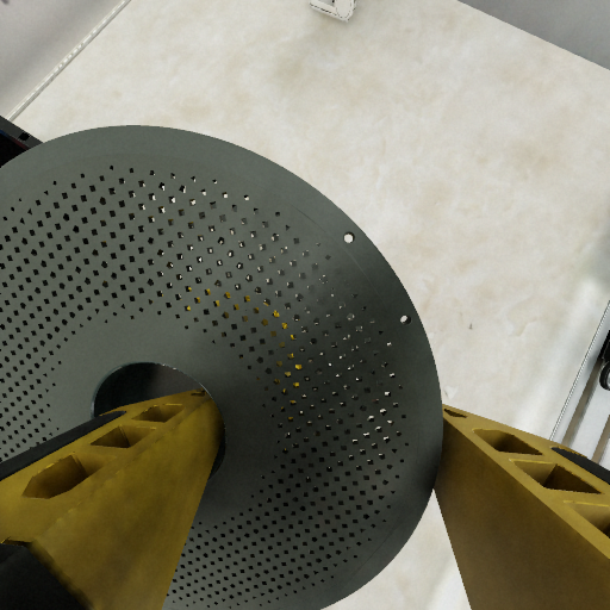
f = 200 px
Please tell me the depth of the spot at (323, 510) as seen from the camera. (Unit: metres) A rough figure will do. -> 0.07 m
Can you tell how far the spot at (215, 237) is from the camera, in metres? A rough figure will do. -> 0.06 m
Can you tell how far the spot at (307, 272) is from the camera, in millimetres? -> 60 mm
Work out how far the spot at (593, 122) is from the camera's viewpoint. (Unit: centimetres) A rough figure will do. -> 25 cm
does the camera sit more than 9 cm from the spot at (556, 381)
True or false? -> true
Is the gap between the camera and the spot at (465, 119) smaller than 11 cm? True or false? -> false
